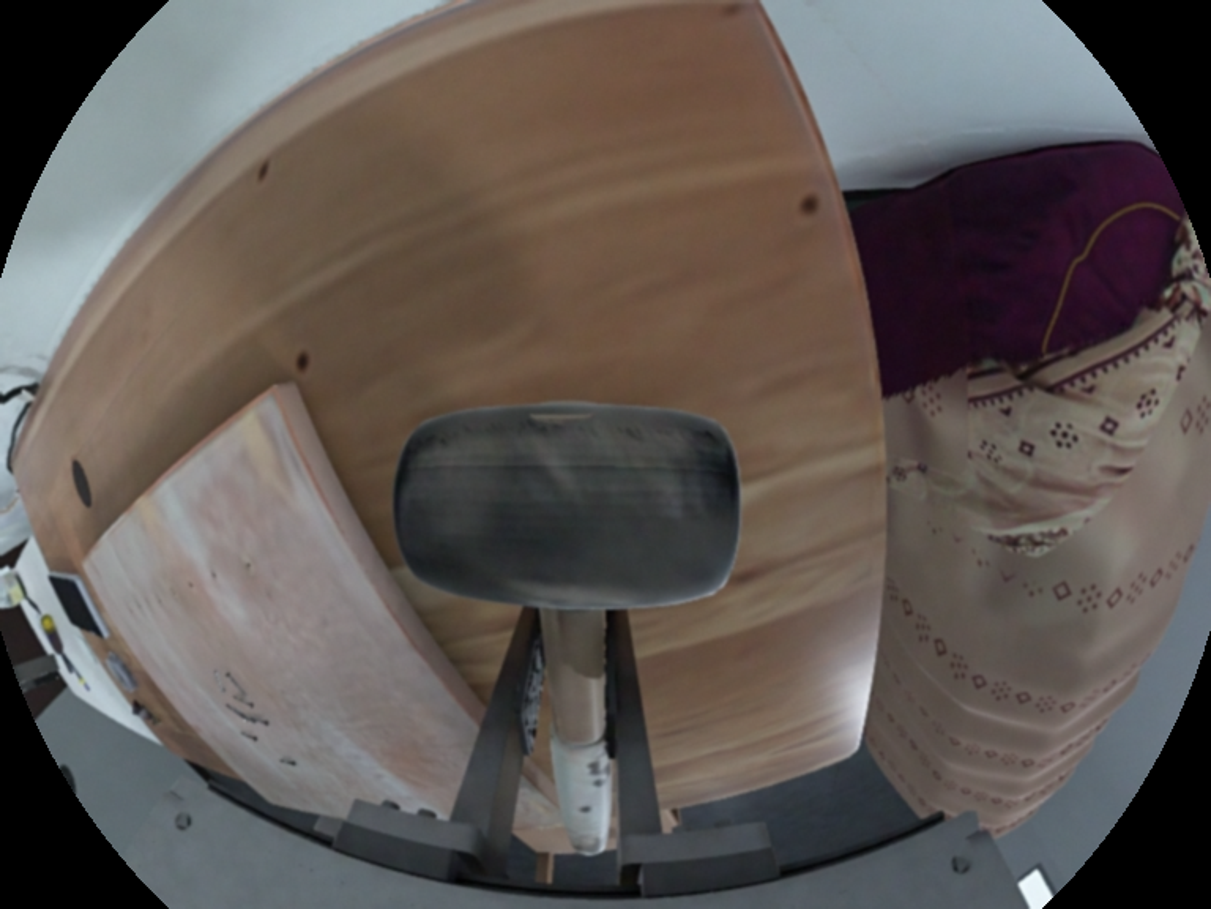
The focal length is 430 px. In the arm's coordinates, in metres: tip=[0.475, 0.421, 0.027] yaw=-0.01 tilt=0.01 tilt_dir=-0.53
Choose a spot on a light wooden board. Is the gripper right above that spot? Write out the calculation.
Light wooden board: pixel (275, 589)
Where the gripper would land: (581, 568)
Gap right in the picture ≈ -0.159 m
Gap up in the picture ≈ -0.016 m
Picture right, in the arm's axes = (cos(yaw), sin(yaw)) = (cos(-0.01), sin(-0.01)) = (1.000, -0.010)
Picture up, in the arm's axes = (-sin(yaw), cos(yaw)) = (0.010, 1.000)
Move = gap right · picture right + gap up · picture up = -0.159 · (1.000, -0.010) + (-0.016) · (0.010, 1.000) = (-0.159, -0.014) m
New position = tip + move = (0.475, 0.421) + (-0.159, -0.014) = (0.316, 0.407) m
Length of the move = √((-0.159)² + (-0.014)²) = 0.160 m
Lined up (within 0.02 m)? 0.160 ≥ 0.02, so no
